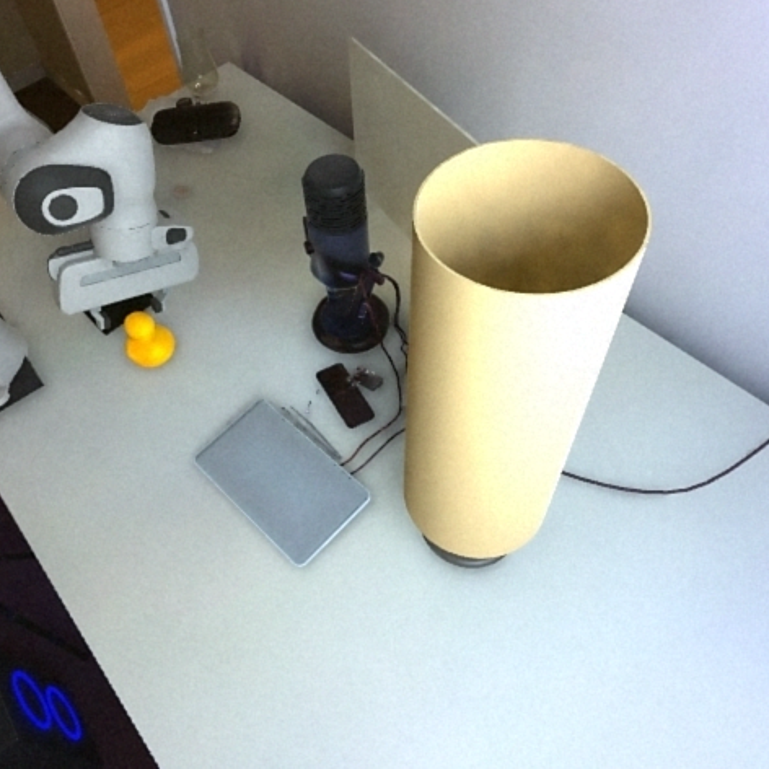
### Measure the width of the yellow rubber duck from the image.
about 2.6 in

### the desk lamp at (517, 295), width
about 5.4 in

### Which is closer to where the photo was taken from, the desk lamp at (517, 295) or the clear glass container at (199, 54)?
the desk lamp

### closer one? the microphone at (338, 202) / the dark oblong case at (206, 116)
the microphone

